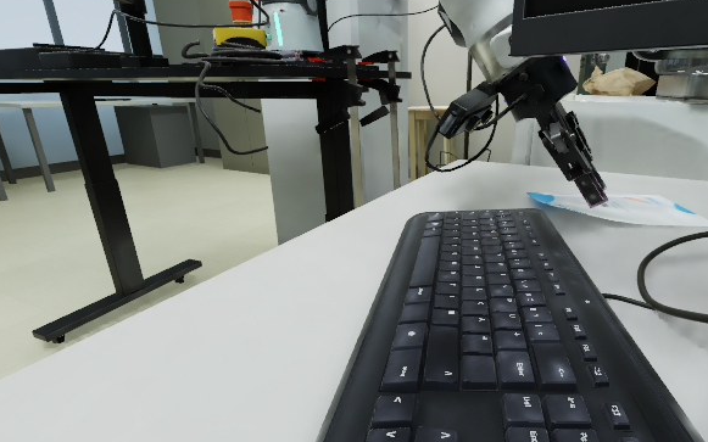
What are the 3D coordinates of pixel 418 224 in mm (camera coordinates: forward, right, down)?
(421, 82, 4)

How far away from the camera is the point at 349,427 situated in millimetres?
177

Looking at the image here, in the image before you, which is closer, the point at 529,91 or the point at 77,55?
the point at 529,91

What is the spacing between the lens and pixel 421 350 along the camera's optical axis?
0.210m

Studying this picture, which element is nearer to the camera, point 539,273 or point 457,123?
point 539,273

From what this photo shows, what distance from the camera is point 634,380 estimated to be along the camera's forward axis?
0.543 feet

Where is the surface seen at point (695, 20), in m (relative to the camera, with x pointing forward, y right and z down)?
(0.165, 0.174, -0.101)

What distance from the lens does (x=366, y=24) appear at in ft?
4.734

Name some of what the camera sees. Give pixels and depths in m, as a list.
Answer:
- brown crumpled paper bag [625,84]: 0.887 m

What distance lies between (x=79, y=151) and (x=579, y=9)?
1.712m

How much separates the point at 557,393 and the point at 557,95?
1.048 feet

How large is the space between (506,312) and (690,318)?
121 mm

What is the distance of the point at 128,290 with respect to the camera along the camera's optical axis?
5.745ft

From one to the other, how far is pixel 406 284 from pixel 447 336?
8.0cm

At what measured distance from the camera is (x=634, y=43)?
188 mm

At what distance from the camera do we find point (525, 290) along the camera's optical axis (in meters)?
0.252

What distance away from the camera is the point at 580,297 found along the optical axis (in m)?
0.238

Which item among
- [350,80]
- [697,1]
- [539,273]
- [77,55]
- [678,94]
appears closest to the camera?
[697,1]
